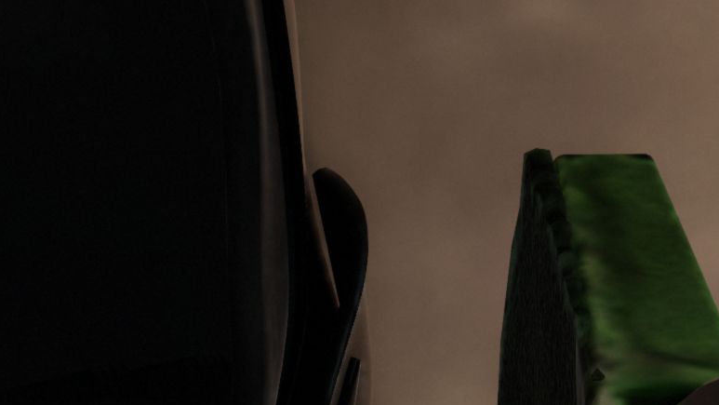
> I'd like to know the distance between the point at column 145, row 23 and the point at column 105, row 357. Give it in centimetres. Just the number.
5
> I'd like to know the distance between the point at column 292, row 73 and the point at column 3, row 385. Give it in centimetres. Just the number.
8
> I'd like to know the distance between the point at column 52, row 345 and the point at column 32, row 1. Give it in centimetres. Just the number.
5
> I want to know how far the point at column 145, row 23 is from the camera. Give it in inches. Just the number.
6
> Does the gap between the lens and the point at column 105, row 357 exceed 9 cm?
Yes
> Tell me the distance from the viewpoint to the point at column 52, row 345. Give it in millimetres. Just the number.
173
